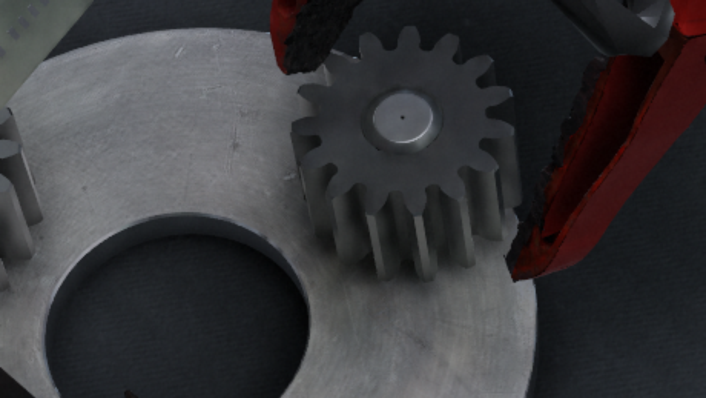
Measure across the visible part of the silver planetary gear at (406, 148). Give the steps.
Physical size ≈ 4.4 cm
Opposite edges: (391, 50), (428, 282)
Size in the image = sqrt((428 - 391)^2 + (282 - 50)^2) = 235 px
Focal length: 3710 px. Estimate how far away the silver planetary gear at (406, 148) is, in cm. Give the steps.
Distance from the camera = focal length * physical size / size in the image = 3710 * 4.4 / 235 = 69.5 cm
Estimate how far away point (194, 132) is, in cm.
72.8
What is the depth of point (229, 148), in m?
0.725
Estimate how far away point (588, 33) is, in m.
0.508
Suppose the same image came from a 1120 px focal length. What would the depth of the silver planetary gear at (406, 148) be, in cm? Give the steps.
Distance from the camera = focal length * physical size / size in the image = 1120 * 4.4 / 235 = 21.0 cm
